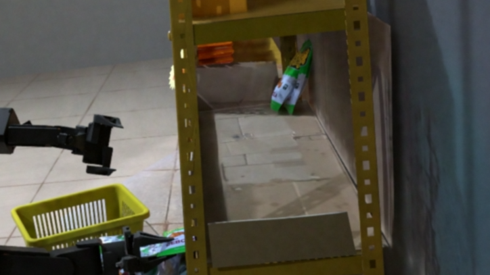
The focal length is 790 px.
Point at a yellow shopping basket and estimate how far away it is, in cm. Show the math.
Location: (22, 218)
Opposite edges: (19, 230), (143, 204)
Size in the image = sqrt((143 - 19)^2 + (230 - 204)^2) = 127 px
Real size: about 36.6 cm
Depth = focal length * real size / size in the image = 790 * 36.6 / 127 = 227.7 cm
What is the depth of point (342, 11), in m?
1.09
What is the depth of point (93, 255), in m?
1.59
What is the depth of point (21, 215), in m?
2.42
